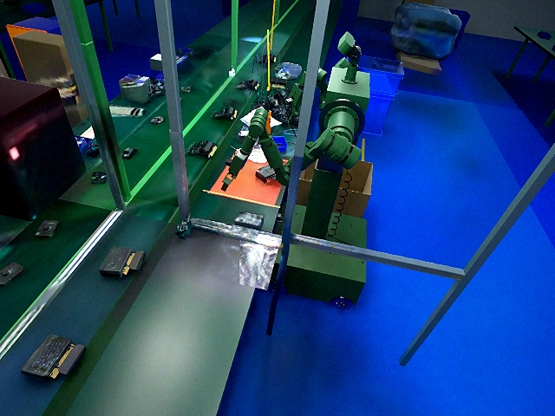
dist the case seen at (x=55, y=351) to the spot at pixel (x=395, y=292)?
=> 1.91 m
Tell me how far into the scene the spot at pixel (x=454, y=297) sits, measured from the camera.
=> 1.47 m
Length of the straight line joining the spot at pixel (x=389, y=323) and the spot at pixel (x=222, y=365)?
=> 1.34 m
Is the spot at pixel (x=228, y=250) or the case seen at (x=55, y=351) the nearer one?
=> the case seen at (x=55, y=351)
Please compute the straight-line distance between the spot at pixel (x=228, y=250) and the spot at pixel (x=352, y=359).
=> 1.02 m
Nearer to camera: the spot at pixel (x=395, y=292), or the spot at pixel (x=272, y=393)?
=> the spot at pixel (x=272, y=393)
